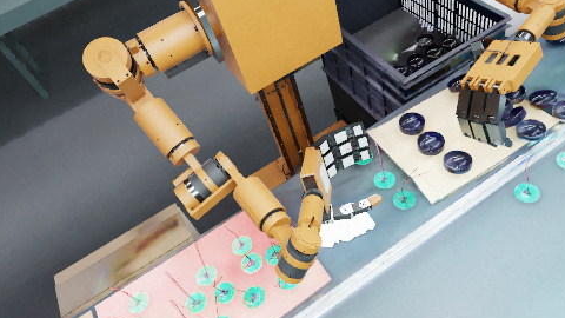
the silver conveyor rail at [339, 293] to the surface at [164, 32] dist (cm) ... 73.9
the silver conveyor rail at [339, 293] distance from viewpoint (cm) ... 110.8
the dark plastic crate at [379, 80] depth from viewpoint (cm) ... 158.9
